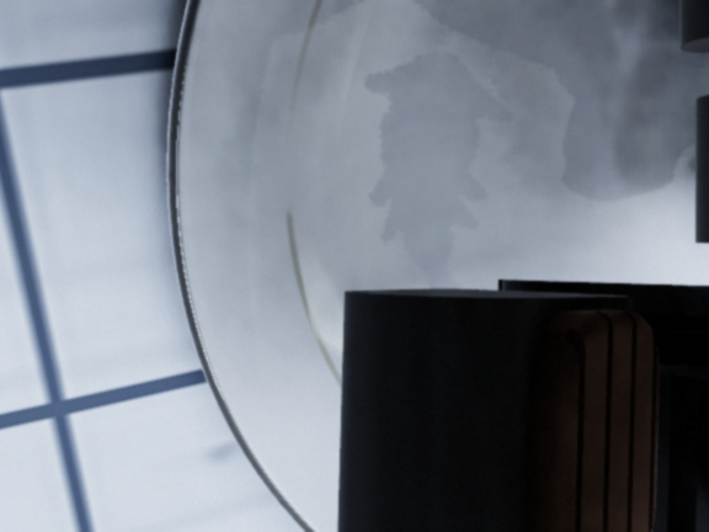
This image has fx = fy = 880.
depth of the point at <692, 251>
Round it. 14 centimeters.
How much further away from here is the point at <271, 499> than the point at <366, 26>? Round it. 3 centimeters.
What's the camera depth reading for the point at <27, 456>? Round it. 12 centimeters.
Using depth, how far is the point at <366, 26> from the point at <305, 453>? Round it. 6 centimeters.
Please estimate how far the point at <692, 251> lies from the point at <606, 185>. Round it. 2 centimeters.
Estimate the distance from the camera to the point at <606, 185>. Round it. 13 centimeters.
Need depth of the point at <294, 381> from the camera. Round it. 12 centimeters.
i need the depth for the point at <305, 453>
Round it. 12 centimeters.
